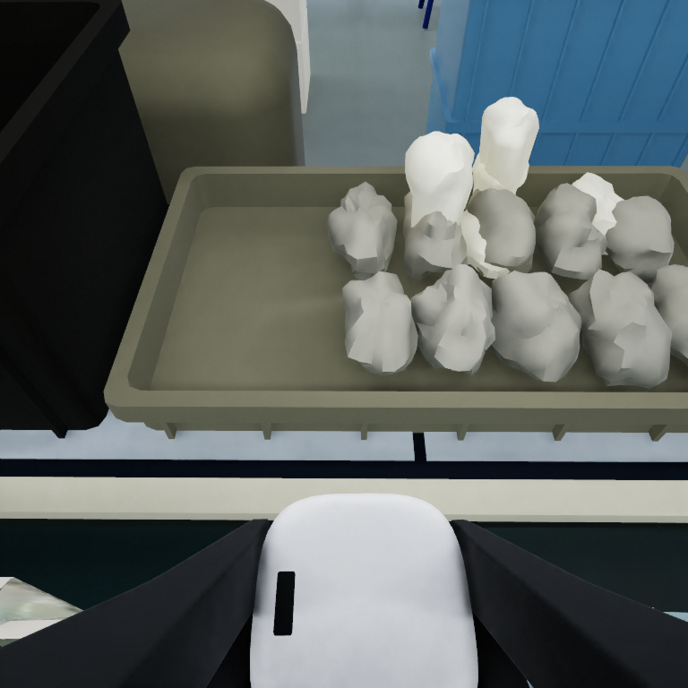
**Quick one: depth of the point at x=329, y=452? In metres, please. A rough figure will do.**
0.45 metres.

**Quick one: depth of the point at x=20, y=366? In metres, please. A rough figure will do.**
0.39 metres.

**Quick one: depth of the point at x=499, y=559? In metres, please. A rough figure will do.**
0.06 metres.

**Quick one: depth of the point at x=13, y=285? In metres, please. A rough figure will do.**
0.34 metres.

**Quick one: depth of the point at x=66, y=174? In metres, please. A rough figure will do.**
0.40 metres.

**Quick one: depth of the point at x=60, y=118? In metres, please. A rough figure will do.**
0.37 metres.

